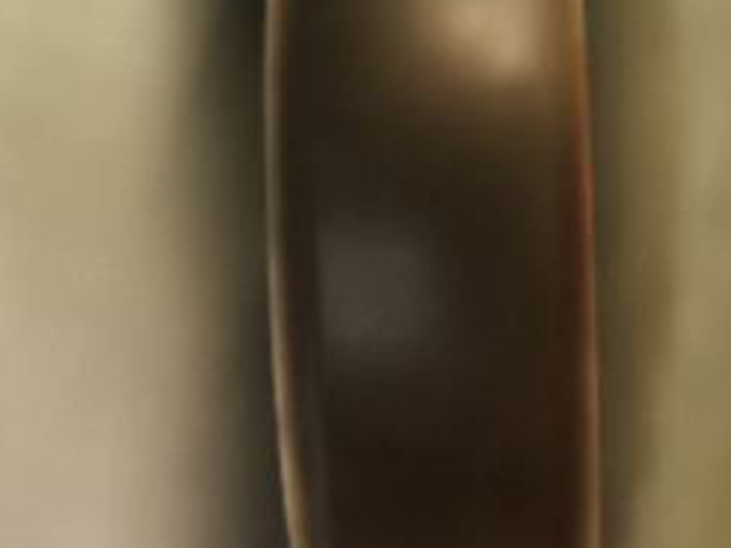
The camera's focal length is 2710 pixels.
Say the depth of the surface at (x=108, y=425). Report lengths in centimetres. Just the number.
6.4
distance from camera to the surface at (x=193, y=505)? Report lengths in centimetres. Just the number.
6.3
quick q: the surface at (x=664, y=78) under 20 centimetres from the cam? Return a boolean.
true
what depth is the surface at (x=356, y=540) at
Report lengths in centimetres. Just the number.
5.8
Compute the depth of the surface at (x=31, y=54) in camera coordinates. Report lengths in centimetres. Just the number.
6.5
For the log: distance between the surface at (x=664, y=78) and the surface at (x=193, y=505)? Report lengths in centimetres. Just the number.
1.5
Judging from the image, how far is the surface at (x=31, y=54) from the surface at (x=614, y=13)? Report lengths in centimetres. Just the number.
1.4
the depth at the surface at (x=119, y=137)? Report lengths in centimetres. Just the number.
6.4
